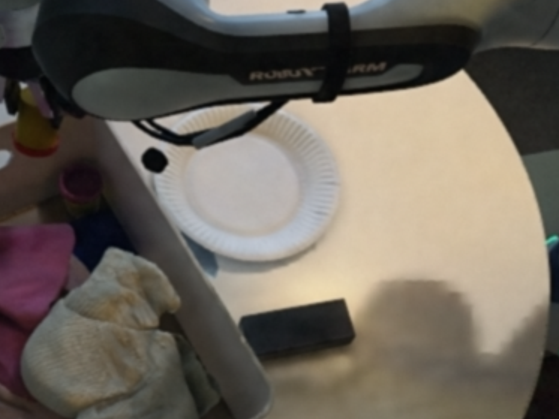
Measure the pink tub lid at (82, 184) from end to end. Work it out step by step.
Physical span ~ 4.8 cm
Endpoints: (58, 184), (103, 184)
Span in the image = 103 - 58 = 45 px
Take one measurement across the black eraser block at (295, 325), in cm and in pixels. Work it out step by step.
Physical span ~ 5.3 cm
Endpoints: (292, 306), (301, 353)
Span in the image = sqrt((301 - 292)**2 + (353 - 306)**2) = 48 px
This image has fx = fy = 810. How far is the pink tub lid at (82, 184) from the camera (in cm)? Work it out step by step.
Depth = focal length * physical span / span in the image = 810 * 4.8 / 45 = 86.4 cm
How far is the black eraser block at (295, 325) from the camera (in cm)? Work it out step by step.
Depth = focal length * physical span / span in the image = 810 * 5.3 / 48 = 89.4 cm
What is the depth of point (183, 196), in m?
0.976
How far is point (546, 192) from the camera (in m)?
1.332
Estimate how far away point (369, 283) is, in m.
0.973
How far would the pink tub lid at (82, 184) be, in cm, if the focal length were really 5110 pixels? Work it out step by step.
Depth = focal length * physical span / span in the image = 5110 * 4.8 / 45 = 545.1 cm
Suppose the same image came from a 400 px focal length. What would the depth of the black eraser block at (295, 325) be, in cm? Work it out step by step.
Depth = focal length * physical span / span in the image = 400 * 5.3 / 48 = 44.2 cm
